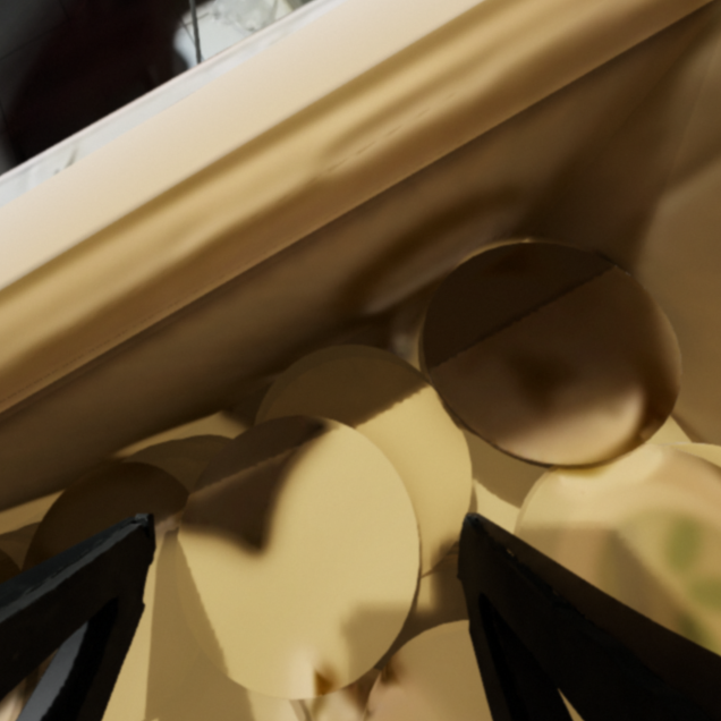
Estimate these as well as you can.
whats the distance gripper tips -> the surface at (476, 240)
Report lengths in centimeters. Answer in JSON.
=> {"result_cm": 8.6}
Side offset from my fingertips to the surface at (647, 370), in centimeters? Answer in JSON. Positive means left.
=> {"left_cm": -7.5}
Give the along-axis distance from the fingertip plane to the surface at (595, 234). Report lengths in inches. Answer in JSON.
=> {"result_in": 1.4}
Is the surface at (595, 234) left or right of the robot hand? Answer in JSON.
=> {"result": "right"}
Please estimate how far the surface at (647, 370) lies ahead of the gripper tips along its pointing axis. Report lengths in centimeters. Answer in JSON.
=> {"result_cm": 0.9}
